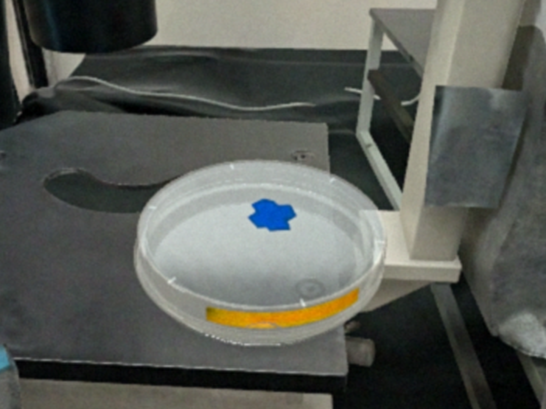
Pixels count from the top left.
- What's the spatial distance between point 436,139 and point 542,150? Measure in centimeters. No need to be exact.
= 3
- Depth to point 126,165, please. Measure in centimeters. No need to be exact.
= 28
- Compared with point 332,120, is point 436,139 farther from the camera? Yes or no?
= No
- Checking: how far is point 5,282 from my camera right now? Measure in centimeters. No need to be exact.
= 21
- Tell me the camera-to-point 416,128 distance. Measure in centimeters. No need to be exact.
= 24
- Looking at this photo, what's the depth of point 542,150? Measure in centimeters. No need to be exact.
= 20
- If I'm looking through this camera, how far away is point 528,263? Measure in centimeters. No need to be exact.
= 22
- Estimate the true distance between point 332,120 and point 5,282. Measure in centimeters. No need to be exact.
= 60
